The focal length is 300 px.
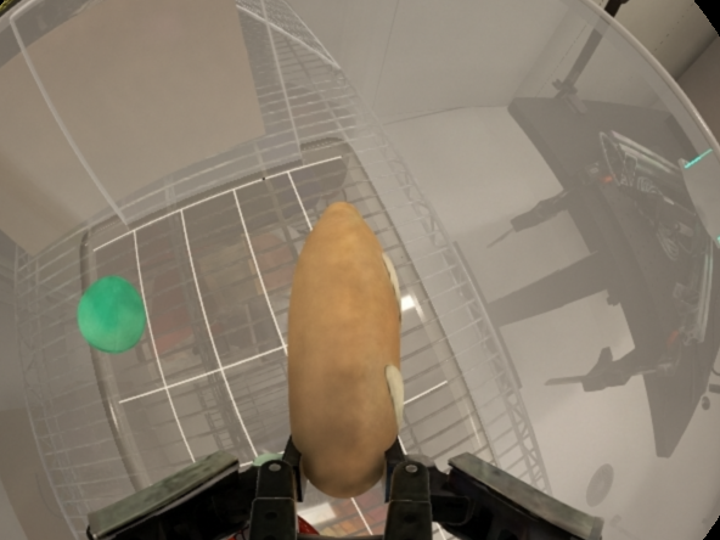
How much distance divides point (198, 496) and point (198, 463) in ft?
0.040

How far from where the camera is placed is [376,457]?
0.100 m

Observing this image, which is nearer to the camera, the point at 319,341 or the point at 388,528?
the point at 388,528

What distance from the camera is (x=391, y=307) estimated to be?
124mm

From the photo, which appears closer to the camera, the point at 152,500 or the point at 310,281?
the point at 152,500

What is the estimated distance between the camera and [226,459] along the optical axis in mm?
82

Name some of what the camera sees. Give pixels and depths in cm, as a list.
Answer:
- loaf (342, 275): 11.5 cm
- green ball (124, 320): 18.9 cm

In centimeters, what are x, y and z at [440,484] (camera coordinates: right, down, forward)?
(2.9, 7.3, 8.4)

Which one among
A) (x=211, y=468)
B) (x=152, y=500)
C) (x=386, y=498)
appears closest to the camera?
(x=152, y=500)

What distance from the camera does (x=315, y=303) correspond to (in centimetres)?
11.3

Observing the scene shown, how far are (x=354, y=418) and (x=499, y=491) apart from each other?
56mm

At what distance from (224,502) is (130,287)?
21.3 cm

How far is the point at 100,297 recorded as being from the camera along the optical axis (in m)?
0.178

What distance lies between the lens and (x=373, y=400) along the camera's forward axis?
10.5 cm

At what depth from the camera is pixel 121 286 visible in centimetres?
19.7

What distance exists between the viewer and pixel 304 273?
122 mm

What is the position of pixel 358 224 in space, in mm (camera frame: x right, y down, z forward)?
(-1, -20, 134)
